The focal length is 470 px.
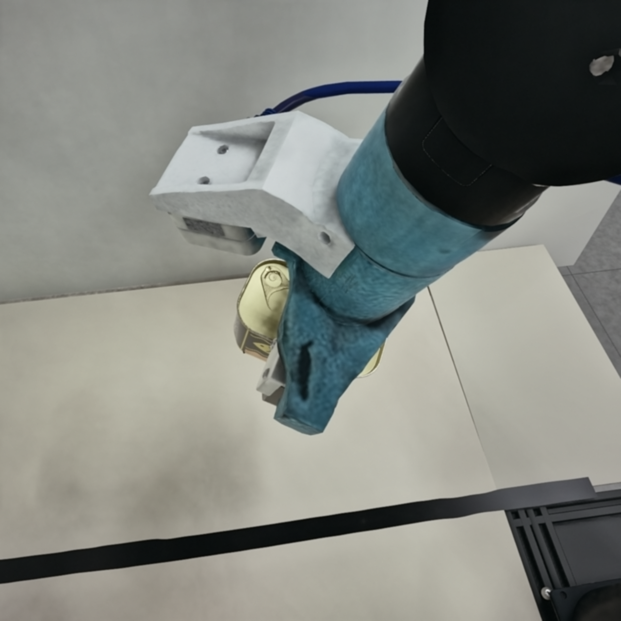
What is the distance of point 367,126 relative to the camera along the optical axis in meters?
0.453

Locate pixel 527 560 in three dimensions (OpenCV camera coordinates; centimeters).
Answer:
(18.7, 21.6, 40.2)

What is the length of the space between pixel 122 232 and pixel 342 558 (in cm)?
40.4

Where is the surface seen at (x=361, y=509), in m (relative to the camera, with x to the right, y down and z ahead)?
(0.046, 0.183, 0.427)

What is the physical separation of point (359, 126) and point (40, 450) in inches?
17.84

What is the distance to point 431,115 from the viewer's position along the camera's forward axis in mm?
123

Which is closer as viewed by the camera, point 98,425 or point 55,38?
point 55,38

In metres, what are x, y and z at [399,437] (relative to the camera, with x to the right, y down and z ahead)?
(0.089, 0.127, 0.466)

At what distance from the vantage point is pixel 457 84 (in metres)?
0.106

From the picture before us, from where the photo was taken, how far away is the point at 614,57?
0.090 meters

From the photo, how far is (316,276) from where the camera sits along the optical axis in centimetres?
21.5

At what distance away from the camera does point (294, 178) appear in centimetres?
17.6

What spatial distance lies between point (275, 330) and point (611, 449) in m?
0.372

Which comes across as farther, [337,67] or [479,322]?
[479,322]

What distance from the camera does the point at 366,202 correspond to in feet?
0.518

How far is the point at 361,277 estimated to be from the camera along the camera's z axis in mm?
185

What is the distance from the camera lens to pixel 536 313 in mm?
548

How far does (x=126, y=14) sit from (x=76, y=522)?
43.4 cm

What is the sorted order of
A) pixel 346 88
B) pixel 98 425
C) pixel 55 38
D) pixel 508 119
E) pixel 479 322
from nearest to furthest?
pixel 508 119 < pixel 346 88 < pixel 55 38 < pixel 98 425 < pixel 479 322

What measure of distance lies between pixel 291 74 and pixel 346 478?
0.371 meters

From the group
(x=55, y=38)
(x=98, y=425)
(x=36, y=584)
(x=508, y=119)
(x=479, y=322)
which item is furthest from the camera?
(x=479, y=322)

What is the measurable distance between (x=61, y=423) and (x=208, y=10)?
1.360 feet

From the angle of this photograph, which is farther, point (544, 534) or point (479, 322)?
point (479, 322)
